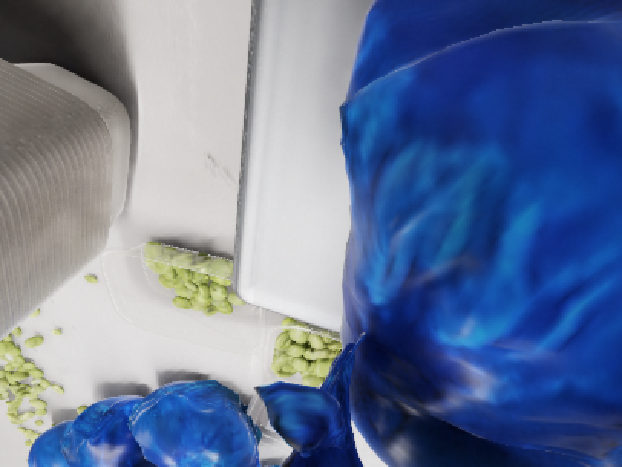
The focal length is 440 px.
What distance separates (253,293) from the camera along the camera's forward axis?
0.996ft

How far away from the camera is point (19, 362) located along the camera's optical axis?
0.687 meters

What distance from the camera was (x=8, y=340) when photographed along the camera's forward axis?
658mm

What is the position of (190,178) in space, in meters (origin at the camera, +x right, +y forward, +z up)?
(-0.105, 0.412, 0.048)

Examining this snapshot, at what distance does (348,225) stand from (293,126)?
0.062 m

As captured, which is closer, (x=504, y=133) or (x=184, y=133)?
(x=504, y=133)

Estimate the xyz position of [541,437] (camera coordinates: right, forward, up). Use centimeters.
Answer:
(5.3, 9.3, -4.7)

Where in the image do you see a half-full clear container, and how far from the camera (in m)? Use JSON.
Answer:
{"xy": [138, 302], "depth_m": 0.501}

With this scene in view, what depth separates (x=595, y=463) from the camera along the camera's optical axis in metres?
0.095

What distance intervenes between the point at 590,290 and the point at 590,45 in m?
0.041

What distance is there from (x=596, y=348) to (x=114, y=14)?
0.377 m

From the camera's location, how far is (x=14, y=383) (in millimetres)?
725

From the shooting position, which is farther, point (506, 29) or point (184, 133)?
point (184, 133)

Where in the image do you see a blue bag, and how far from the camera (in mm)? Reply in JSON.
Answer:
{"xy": [602, 173], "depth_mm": 67}

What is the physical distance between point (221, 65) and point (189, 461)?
18.29 inches

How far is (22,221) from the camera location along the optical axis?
0.299 meters

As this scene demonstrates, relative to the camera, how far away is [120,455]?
23.61 inches

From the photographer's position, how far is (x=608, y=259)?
0.071 m

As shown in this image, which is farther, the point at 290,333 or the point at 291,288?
the point at 290,333
